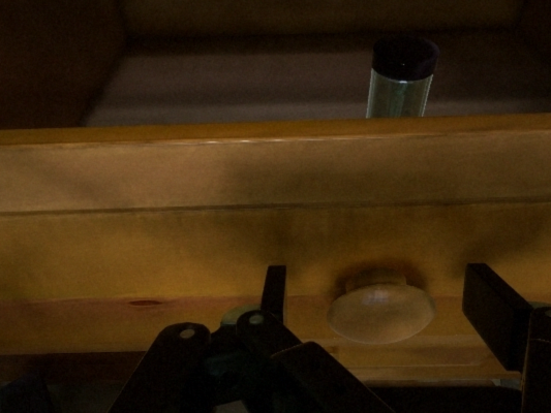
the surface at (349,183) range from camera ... 14 cm
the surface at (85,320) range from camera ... 21 cm
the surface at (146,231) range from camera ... 15 cm
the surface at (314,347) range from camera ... 9 cm
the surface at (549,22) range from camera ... 41 cm
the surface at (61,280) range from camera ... 18 cm
